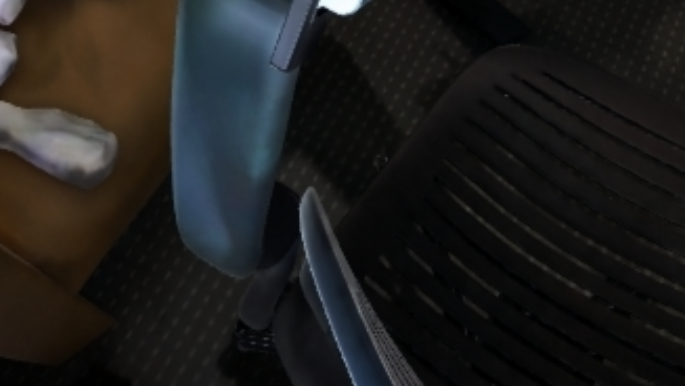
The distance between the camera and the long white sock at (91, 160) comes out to 656mm.
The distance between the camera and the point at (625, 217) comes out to 710mm.
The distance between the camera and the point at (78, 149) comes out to 656mm.
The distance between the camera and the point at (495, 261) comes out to 707mm.
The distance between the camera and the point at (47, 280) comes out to 655mm.
